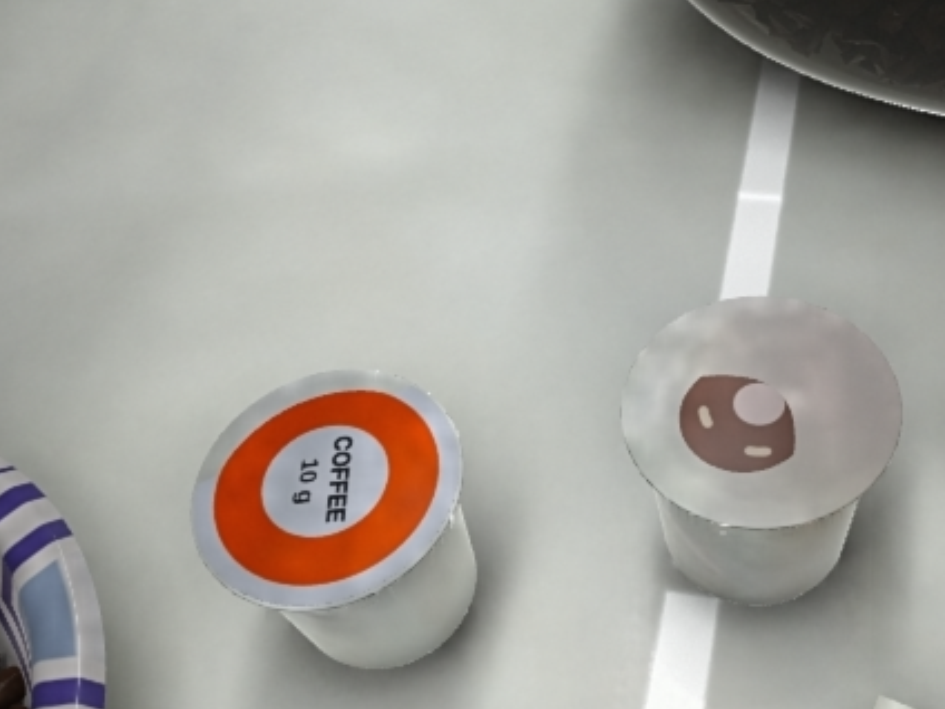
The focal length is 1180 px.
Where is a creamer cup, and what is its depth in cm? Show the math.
Location: (729, 386)
Edge pixels: (678, 568), (818, 305)
Size in the image = √((818 − 678)² + (568 − 305)²) = 298 px
Real size ≈ 5.9 cm
Depth = focal length × real size ÷ size in the image = 1180 × 5.9 ÷ 298 = 23.4 cm
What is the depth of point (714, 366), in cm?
21.7
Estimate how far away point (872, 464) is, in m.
0.202
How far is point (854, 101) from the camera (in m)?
0.317
